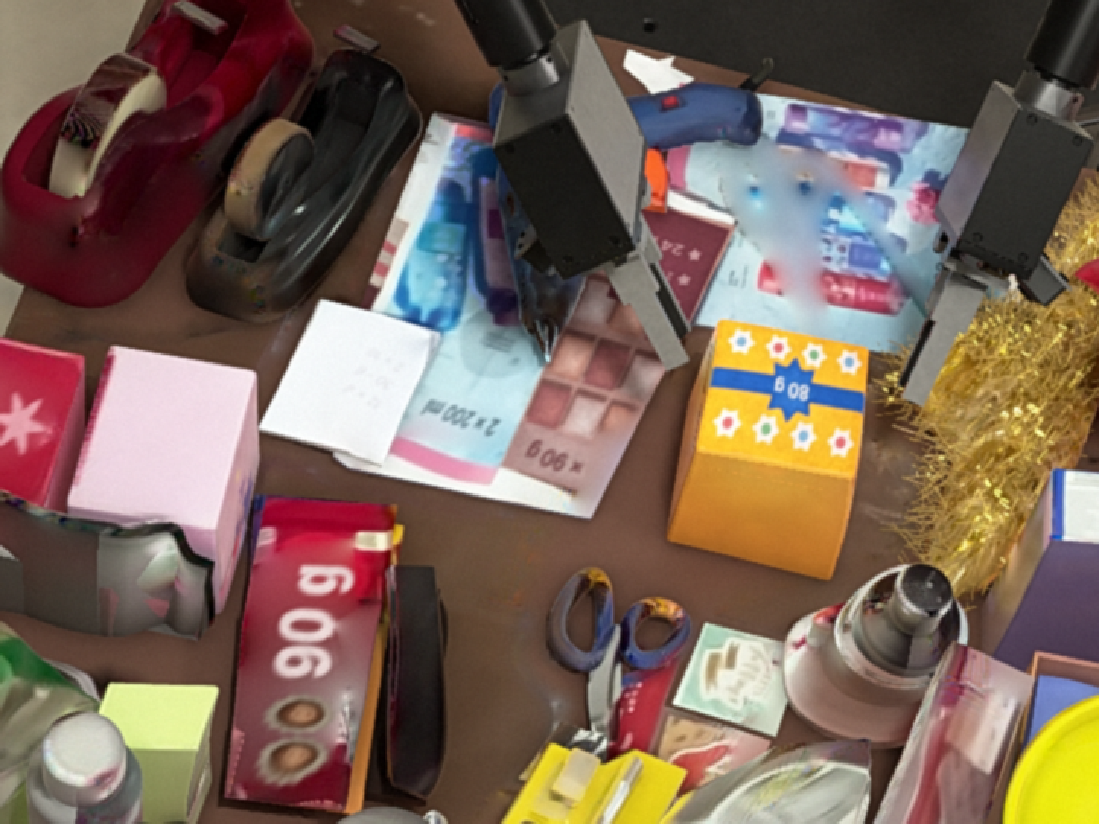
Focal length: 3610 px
The estimated width of the white paper note at (363, 380) is 0.07 m.
The 3D distance between the black tape dispenser at (317, 206) and the orange gift box at (769, 535) comes to 0.32 m.
